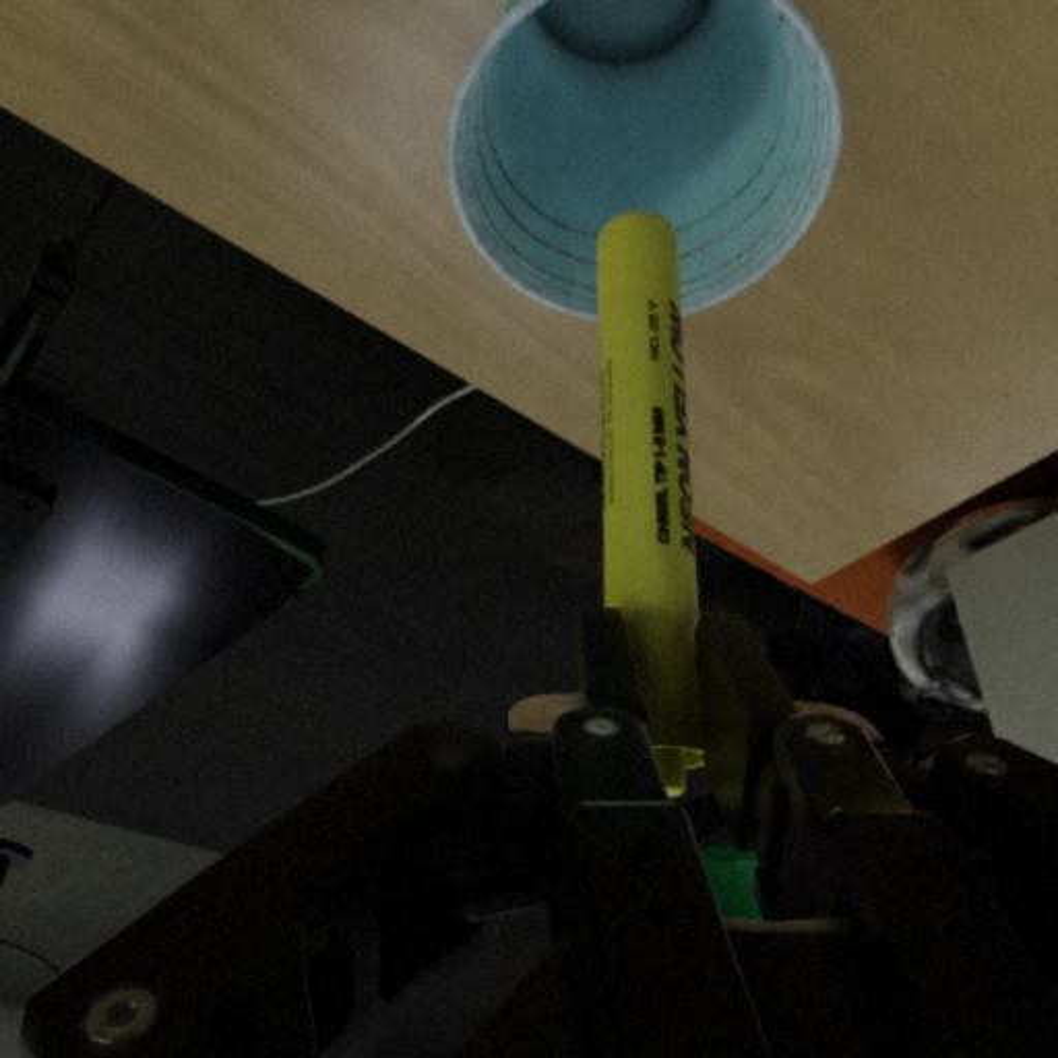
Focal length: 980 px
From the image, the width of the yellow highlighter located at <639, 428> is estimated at 1.7 cm.
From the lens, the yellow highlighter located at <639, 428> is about 18.5 cm away.
